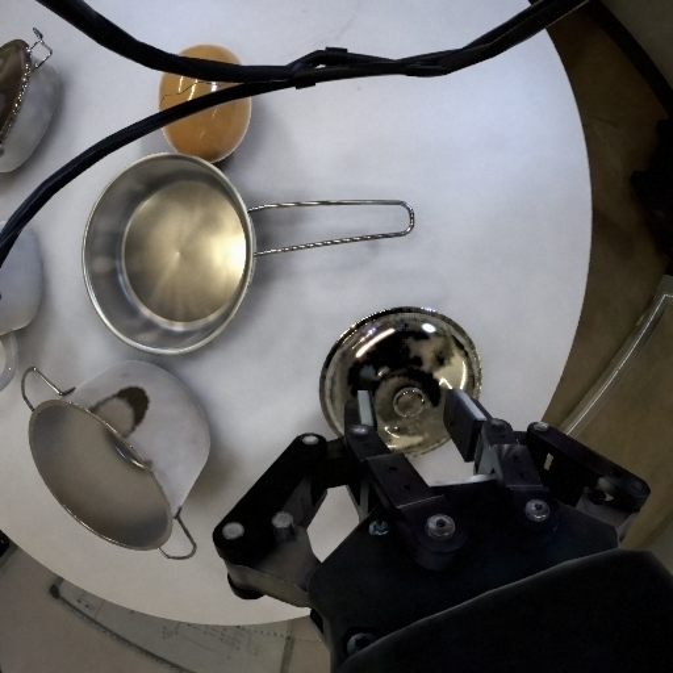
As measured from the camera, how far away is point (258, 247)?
0.161 metres

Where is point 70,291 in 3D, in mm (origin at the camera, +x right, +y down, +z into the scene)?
(-174, -30, 166)

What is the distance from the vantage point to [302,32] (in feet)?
0.420

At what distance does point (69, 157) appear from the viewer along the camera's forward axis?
0.469 feet

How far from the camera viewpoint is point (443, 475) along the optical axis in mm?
196

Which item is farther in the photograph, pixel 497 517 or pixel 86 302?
pixel 86 302

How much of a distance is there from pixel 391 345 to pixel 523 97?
0.547ft

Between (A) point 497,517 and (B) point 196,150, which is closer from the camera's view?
(A) point 497,517

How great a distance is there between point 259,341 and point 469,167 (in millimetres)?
146

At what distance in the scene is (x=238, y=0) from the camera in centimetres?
11.9

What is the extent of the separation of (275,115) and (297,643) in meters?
1.675

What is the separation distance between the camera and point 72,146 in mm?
141

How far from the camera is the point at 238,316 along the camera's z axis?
17.0 cm

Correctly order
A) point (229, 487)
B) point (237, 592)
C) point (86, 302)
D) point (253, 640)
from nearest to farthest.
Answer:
point (237, 592)
point (86, 302)
point (229, 487)
point (253, 640)

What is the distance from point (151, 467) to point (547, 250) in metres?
0.231

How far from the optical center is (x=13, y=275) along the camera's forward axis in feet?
0.442

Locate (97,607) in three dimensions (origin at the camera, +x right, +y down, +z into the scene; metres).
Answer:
(-0.781, 0.888, 0.615)
